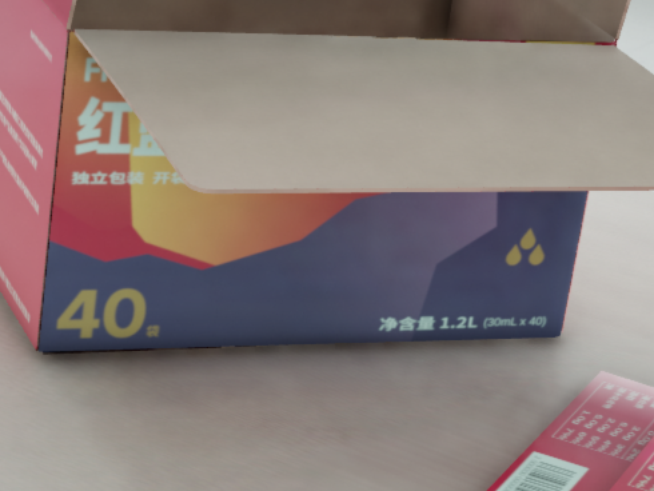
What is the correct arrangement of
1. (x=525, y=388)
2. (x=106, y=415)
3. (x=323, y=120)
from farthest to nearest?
(x=525, y=388), (x=106, y=415), (x=323, y=120)

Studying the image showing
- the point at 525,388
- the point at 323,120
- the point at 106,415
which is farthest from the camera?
the point at 525,388

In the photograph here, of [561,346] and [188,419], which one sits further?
[561,346]

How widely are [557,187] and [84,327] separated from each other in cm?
21.4

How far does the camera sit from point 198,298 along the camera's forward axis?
37.44 inches

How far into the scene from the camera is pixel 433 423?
926 millimetres

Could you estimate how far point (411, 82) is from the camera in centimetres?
88.9

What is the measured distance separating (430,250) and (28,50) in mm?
177

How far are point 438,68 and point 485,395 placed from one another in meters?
0.134

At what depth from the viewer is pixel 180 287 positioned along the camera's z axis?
94.7 cm

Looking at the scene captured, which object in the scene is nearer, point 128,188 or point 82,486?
point 82,486

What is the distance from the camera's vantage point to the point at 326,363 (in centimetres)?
96.5

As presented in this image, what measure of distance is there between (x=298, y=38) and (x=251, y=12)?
17.1cm

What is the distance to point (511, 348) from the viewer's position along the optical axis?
3.286 ft

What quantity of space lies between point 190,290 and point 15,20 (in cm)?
12.4

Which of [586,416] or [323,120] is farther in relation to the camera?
[586,416]

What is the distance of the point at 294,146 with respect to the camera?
32.05 inches

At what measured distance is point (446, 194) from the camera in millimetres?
971

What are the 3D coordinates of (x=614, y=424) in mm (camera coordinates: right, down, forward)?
(108, 67, 925)

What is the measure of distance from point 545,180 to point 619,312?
24.3cm

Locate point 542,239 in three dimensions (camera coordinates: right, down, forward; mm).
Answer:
(87, -2, 995)

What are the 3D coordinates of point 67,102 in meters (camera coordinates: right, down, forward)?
(-0.095, -0.052, 0.900)

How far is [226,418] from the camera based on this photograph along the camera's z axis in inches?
35.77
